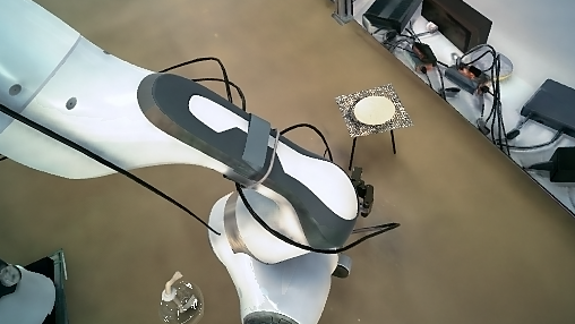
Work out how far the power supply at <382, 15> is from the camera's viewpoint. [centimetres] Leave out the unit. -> 115.3
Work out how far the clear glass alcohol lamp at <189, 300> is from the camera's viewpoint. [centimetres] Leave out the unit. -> 62.5
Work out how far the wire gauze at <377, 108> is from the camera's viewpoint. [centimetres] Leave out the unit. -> 76.2
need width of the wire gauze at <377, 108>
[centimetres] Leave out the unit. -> 12.4
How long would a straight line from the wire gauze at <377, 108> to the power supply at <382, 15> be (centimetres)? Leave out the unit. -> 51.3
